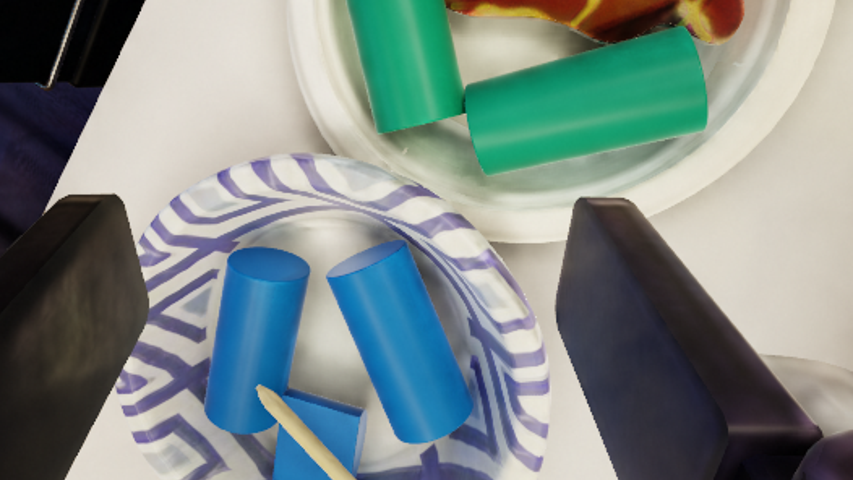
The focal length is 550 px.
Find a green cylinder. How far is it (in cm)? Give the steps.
Pixel: (599, 101)
Edges: (574, 55), (599, 153)
Apparent size = √((599 - 574)² + (153 - 55)²) = 101 px
Physical size ≈ 2.9 cm
Depth = focal length × physical size / apparent size = 550 × 2.9 / 101 = 15.8 cm
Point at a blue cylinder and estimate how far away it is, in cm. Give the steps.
Pixel: (274, 292)
Edges: (235, 432), (272, 248)
Apparent size = √((272 - 235)² + (432 - 248)²) = 188 px
Physical size ≈ 6.6 cm
Depth = focal length × physical size / apparent size = 550 × 6.6 / 188 = 19.3 cm
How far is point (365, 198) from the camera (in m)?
0.159
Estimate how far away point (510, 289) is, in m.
0.154
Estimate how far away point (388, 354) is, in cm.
17.2
